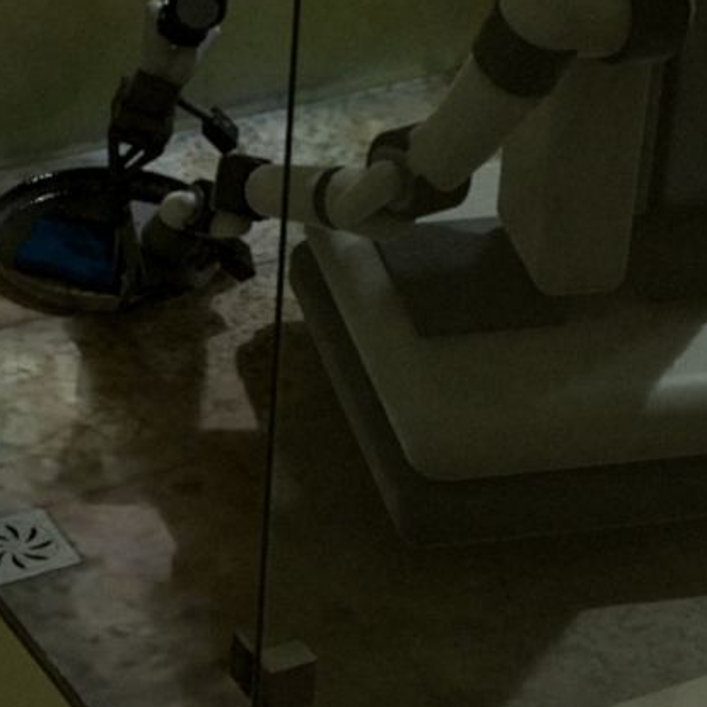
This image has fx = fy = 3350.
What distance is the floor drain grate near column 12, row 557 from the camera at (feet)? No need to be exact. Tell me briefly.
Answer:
Estimated at 11 ft.
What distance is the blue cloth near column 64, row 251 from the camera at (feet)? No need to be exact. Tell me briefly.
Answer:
Estimated at 12 ft.
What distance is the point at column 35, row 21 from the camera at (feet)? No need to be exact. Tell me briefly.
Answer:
Estimated at 12 ft.
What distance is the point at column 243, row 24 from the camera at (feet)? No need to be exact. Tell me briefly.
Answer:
Estimated at 13 ft.
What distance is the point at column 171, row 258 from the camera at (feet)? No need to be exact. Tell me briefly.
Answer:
Estimated at 11 ft.
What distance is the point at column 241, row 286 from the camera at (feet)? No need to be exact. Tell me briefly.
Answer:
Estimated at 12 ft.
